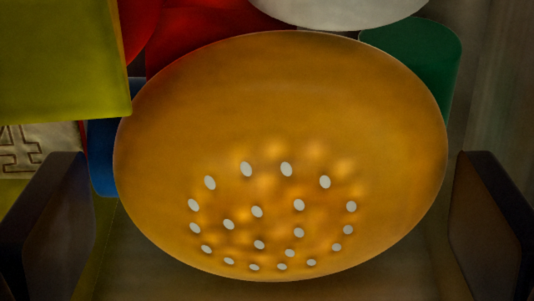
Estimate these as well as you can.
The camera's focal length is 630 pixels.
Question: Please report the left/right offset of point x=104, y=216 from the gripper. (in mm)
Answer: 43 millimeters to the left

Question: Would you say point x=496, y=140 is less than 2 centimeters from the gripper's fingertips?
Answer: nope

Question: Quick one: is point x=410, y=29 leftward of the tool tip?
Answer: nope

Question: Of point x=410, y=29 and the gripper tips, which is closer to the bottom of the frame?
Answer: the gripper tips

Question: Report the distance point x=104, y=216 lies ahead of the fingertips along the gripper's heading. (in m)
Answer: approximately 0.018 meters

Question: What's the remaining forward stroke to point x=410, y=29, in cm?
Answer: approximately 1.5 centimeters

